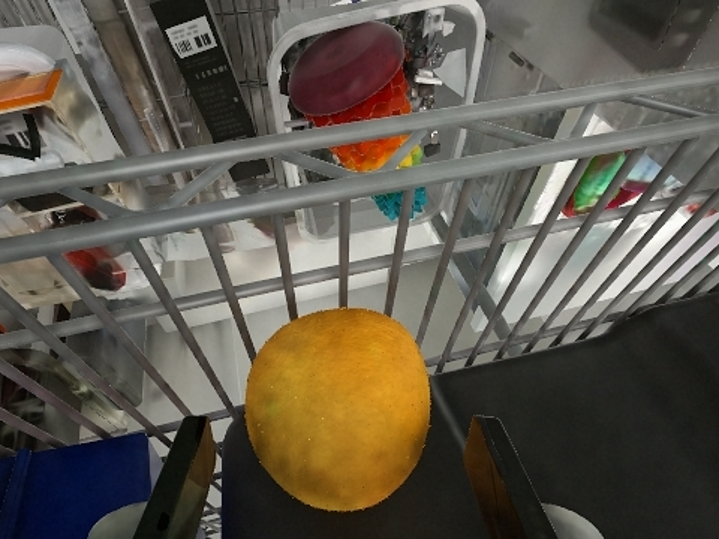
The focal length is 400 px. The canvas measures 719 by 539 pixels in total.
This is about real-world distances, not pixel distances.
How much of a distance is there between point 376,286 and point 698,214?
3.943 ft

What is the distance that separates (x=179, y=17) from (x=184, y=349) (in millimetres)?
1005

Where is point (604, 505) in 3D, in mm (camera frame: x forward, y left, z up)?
(189, -108, -106)

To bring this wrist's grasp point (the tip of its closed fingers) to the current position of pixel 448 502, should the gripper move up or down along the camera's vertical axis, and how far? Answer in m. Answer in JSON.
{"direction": "down", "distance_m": 0.044}

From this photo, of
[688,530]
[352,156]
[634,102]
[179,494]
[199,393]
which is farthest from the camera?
[199,393]

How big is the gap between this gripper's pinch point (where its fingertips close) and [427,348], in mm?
1142

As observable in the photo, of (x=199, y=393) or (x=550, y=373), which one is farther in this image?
(x=199, y=393)

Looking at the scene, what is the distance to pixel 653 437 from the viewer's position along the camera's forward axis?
213 mm

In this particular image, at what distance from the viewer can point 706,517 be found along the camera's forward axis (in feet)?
0.624

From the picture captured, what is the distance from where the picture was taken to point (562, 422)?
215 millimetres

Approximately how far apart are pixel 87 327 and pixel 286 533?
107 millimetres

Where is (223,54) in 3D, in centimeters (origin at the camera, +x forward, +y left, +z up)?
(49.9, 17.6, 27.5)

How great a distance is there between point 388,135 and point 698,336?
0.211 m

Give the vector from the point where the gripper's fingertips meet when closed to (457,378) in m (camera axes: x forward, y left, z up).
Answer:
(0.095, -0.061, -0.013)

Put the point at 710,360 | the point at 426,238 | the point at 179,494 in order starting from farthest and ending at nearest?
the point at 426,238 → the point at 710,360 → the point at 179,494

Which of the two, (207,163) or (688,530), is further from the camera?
(688,530)

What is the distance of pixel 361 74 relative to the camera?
45.3 cm

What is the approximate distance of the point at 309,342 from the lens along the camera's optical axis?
0.123m

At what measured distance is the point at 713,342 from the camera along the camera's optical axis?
225 mm

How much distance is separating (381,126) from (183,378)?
1230 mm

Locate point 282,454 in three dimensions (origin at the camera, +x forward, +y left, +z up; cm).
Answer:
(11.2, 2.2, -5.3)

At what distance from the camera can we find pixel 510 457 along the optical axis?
0.358 feet

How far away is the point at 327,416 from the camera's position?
0.361 ft

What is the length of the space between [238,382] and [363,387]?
45.11 inches

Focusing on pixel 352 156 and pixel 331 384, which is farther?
pixel 352 156

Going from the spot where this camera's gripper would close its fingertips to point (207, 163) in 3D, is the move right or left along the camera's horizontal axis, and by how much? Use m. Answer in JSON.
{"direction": "left", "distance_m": 0.037}

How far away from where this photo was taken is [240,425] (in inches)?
7.56
